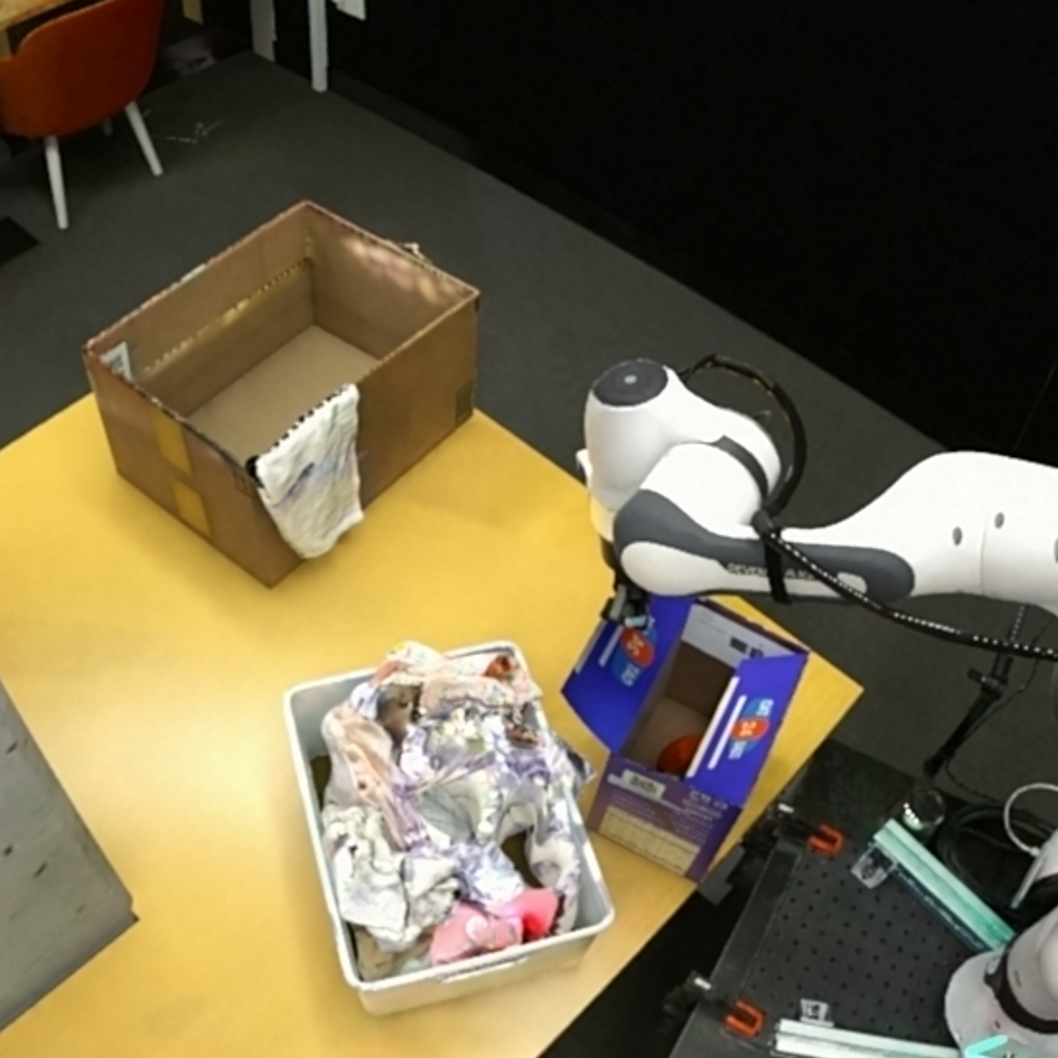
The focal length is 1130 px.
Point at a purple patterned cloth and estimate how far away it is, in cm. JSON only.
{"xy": [460, 757], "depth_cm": 126.9}
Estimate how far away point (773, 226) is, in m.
2.92
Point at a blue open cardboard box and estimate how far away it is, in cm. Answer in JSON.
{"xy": [724, 676], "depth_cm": 141.3}
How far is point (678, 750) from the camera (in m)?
1.38
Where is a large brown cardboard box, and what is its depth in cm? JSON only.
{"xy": [184, 410], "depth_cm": 179.3}
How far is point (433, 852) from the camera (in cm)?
121.7
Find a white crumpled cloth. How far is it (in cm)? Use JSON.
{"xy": [356, 854], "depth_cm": 118.7}
